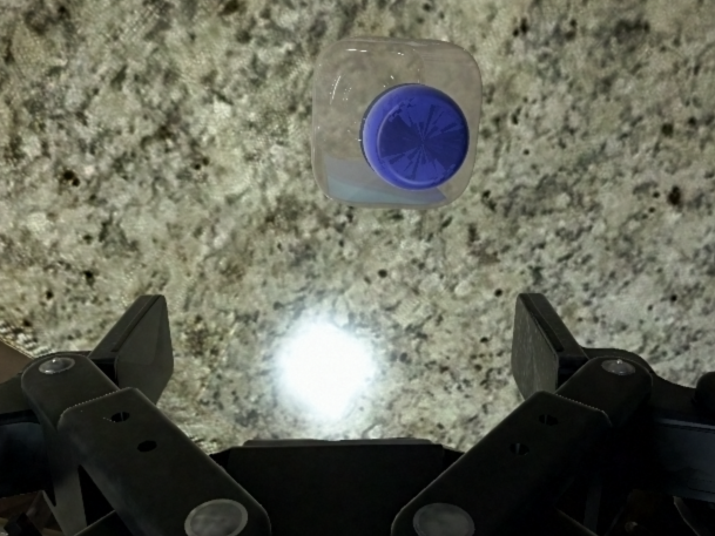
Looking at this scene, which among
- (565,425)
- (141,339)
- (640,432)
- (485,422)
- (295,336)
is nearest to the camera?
(565,425)

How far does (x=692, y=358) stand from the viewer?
1.373 feet

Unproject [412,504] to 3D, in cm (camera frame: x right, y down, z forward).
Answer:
(0.6, 2.7, 7.2)

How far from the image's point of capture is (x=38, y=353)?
0.39 meters

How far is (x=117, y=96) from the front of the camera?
33.9cm

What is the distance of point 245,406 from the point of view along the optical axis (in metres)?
0.41

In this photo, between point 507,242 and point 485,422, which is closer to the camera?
point 507,242

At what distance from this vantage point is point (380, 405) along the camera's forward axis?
1.360ft

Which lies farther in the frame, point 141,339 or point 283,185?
point 283,185

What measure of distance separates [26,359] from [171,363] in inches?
15.77

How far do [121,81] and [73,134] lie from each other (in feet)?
0.13

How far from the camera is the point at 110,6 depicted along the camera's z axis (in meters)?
0.32

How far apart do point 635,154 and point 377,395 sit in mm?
219

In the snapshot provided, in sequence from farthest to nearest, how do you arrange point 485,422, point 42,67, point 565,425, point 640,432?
point 485,422, point 42,67, point 640,432, point 565,425

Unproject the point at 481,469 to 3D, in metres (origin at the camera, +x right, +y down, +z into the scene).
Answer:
(0.016, 0.025, 0.078)

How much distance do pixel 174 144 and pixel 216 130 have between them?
2.5cm

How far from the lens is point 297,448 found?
9.3cm

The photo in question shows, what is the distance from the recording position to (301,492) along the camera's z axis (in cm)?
8.4

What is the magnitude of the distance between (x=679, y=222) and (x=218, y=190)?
0.922 ft

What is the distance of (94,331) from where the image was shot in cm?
38.3

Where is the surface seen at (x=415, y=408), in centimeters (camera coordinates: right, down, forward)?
(3.9, 9.5, 41.7)

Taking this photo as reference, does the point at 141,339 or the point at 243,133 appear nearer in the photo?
the point at 141,339

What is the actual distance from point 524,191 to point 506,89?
0.06m
